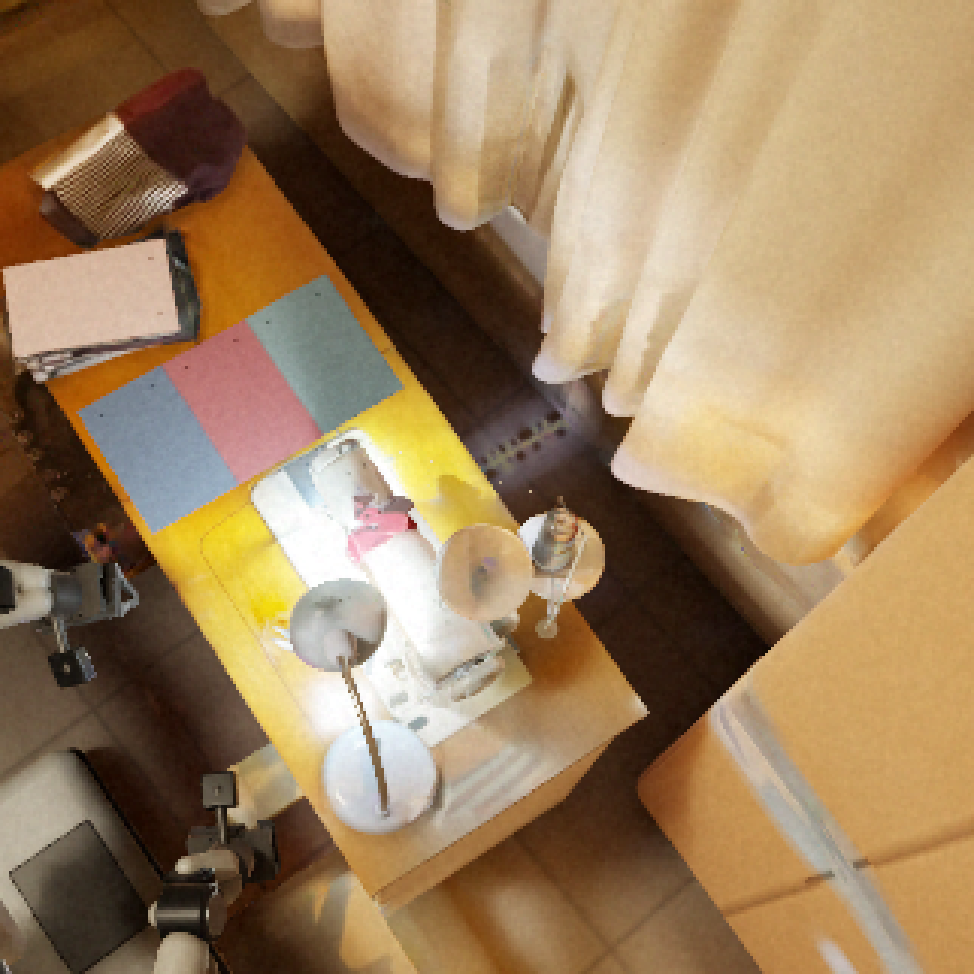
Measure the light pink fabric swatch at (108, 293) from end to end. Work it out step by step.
True span ≈ 22.3 cm
Opposite edges: (9, 311), (171, 283)
Span in the image = √((171 - 9)² + (311 - 283)²) = 164 px
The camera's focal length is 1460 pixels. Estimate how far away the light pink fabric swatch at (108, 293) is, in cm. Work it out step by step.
Distance = focal length · true span / span in the image = 1460 · 22.3 / 164 = 198.5 cm
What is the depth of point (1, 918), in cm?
187.7
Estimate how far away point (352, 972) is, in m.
2.13
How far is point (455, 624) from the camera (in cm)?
169.7
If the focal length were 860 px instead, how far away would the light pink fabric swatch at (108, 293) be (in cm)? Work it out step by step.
Distance = focal length · true span / span in the image = 860 · 22.3 / 164 = 116.9 cm
